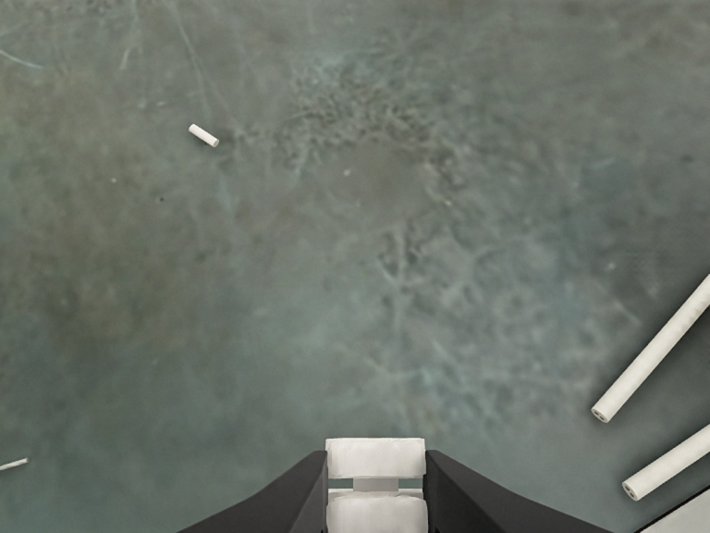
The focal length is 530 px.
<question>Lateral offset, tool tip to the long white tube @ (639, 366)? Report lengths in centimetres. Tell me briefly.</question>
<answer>Close to 8.4 centimeters to the right.</answer>
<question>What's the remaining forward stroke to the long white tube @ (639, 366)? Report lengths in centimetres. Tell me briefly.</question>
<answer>6.4 centimeters.</answer>
